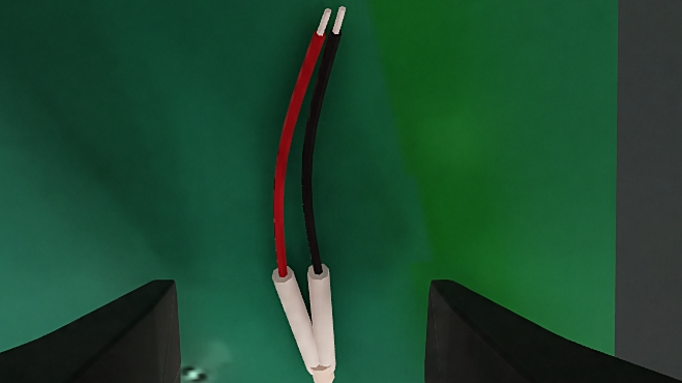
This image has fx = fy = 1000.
Prompt: I need to point straight at pixel (313, 351). How much left/right, how much up/down (inches)?
Response: 0.1 in to the right, 0.5 in down.

Prompt: How far in the gripper's pointing direction does pixel (328, 372) lie beyond the fingertips (inches)?
Response: 0.5 in.

Prompt: Moving forward 0.9 in along where it's aimed, does the hand stay short of pixel (313, 351)? Yes or no?
Response: No.

